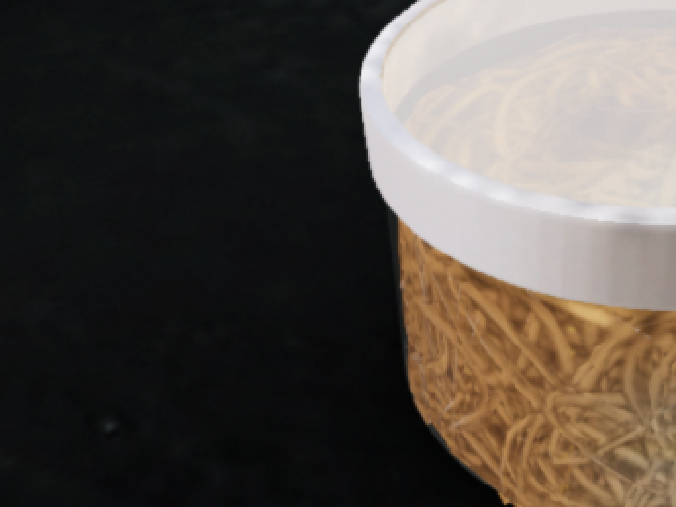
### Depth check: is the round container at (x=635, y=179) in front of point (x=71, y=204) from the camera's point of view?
yep

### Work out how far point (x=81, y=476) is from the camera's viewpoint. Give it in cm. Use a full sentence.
Point (x=81, y=476) lies at roughly 15.4 centimeters from the camera.

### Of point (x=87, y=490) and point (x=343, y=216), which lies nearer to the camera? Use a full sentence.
For point (x=87, y=490) versus point (x=343, y=216), closer to the camera is point (x=87, y=490).

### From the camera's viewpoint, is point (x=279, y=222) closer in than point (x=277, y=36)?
yep

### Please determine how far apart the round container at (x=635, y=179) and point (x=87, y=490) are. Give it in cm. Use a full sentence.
Going straight from the round container at (x=635, y=179) to point (x=87, y=490) covers 10.9 centimeters.

